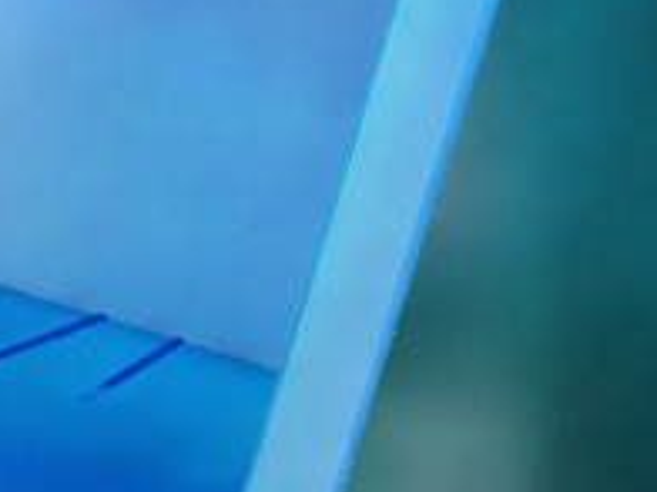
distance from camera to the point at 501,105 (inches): 11.4
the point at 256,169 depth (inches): 11.5
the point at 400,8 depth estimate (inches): 4.9
